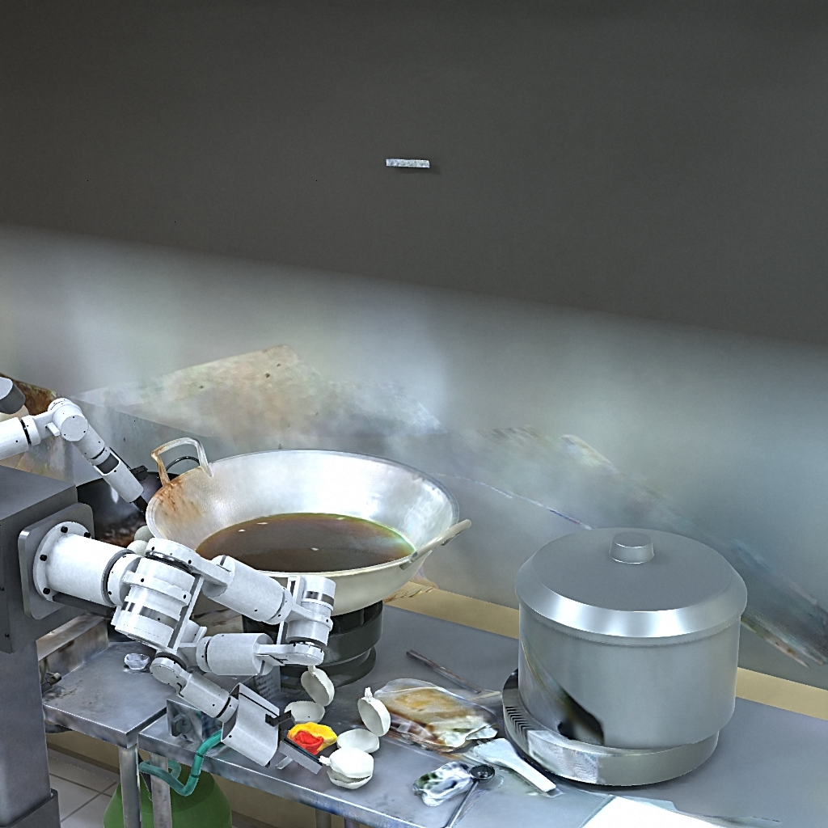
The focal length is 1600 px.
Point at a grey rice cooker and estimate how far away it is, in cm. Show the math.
Pixel: (643, 618)
Edge pixels: (608, 785), (638, 528)
Apparent size = √((638 - 608)² + (785 - 528)²) = 259 px
Actual size ≈ 45.9 cm
Depth = focal length × actual size / apparent size = 1600 × 45.9 / 259 = 283.6 cm
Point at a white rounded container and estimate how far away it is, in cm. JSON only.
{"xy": [382, 721], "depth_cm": 294.7}
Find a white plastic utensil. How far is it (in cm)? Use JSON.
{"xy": [490, 745], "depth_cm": 296.5}
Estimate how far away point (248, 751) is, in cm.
274.8
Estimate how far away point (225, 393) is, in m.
3.831
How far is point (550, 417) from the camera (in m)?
3.368
